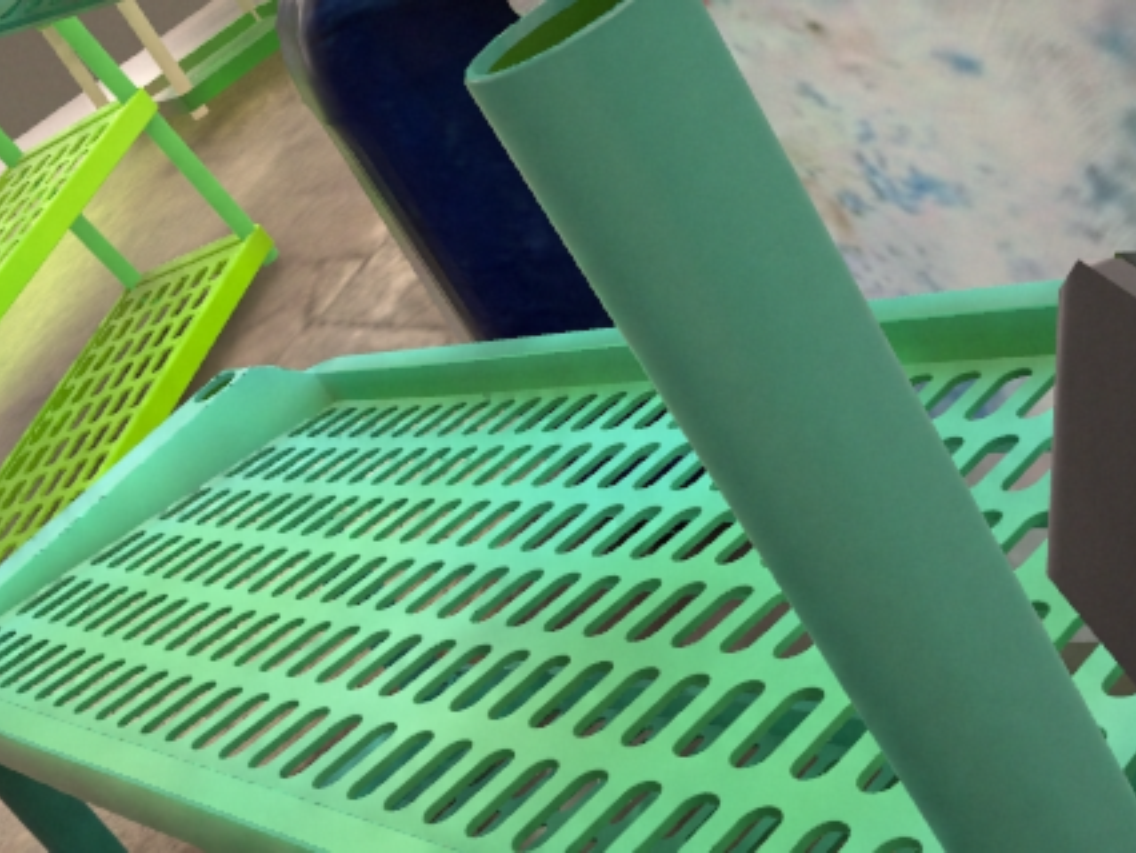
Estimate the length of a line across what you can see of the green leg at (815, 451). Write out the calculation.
Real size ~ 2.3 cm
Edge pixels: (728, 506), (914, 390)
Apparent size = sqrt((914 - 728)**2 + (506 - 390)**2) = 219 px
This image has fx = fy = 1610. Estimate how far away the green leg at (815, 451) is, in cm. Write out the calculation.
Distance from the camera = focal length * real size / apparent size = 1610 * 2.3 / 219 = 16.9 cm
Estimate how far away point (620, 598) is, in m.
0.41
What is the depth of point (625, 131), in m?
0.15
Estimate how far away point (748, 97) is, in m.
0.15
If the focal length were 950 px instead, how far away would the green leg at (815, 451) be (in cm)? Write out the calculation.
Distance from the camera = focal length * real size / apparent size = 950 * 2.3 / 219 = 10.0 cm
